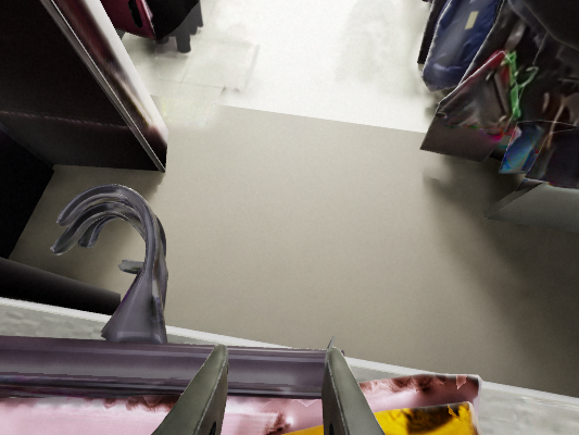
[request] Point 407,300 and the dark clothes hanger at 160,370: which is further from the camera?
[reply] point 407,300
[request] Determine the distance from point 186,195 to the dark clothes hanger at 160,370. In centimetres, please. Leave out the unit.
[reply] 146.9
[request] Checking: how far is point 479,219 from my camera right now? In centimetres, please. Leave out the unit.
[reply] 153.1
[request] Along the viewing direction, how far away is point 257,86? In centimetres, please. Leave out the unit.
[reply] 183.3
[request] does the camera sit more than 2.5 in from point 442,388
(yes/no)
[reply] yes
